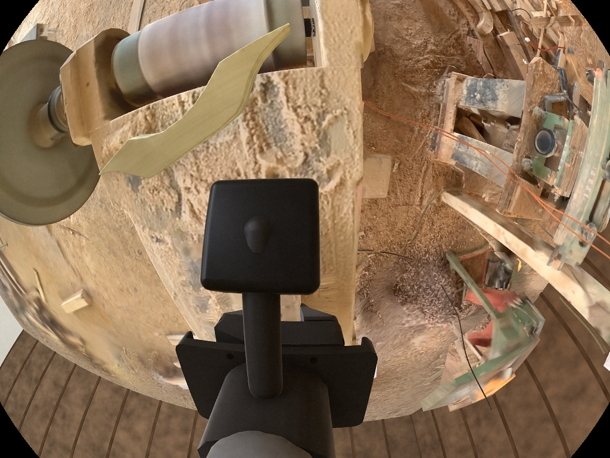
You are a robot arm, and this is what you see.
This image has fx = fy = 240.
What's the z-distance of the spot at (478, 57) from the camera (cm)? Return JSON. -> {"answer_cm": 77.1}
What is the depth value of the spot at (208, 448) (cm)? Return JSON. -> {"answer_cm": 5.9}
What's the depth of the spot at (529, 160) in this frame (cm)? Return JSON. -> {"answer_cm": 41.7}
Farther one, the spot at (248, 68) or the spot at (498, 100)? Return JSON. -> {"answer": "spot at (498, 100)"}
